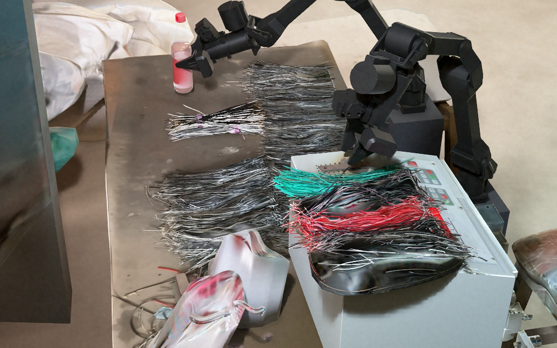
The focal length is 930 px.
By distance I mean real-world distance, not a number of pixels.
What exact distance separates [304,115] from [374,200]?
76.7 cm

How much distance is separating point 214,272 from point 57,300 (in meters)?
1.053

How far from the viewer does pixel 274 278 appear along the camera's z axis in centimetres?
176.6

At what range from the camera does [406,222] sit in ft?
5.318

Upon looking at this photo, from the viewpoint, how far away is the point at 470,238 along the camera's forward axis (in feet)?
5.392

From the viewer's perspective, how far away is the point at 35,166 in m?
2.449

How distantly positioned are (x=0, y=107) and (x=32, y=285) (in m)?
0.589

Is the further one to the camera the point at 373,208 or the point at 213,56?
the point at 213,56

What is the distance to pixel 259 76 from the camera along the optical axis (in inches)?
101.04

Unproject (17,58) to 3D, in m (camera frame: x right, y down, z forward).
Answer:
(-0.640, -0.282, 2.275)

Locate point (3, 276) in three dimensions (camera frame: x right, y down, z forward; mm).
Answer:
(-788, 294, 2664)

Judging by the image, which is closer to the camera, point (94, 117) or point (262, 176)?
point (262, 176)

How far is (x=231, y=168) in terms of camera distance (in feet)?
7.159

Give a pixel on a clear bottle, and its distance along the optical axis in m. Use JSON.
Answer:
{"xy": [182, 75], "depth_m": 2.451}

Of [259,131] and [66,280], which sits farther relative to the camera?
[66,280]

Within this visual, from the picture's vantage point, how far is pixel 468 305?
1.594 meters

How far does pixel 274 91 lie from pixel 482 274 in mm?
1099

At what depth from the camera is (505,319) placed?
163.2 centimetres
